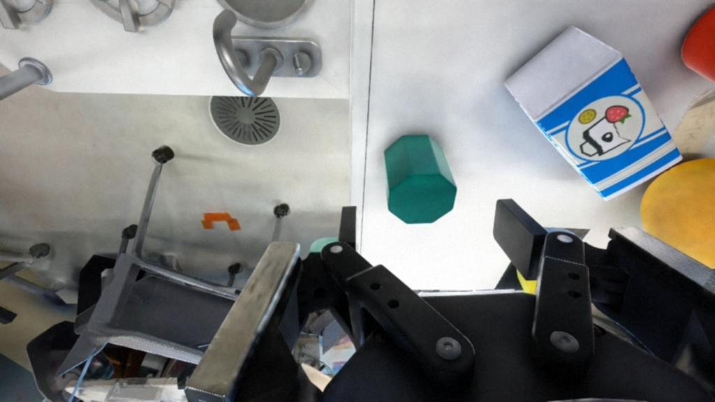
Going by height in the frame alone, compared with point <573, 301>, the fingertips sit higher.
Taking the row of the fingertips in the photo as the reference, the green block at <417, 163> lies above it.
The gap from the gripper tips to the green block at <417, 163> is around 2.6 cm.
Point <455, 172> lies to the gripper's right.
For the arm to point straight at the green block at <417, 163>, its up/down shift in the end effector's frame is 2.0 cm up.
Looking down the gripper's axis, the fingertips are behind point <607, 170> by 0.5 cm.
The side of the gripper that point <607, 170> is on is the right.
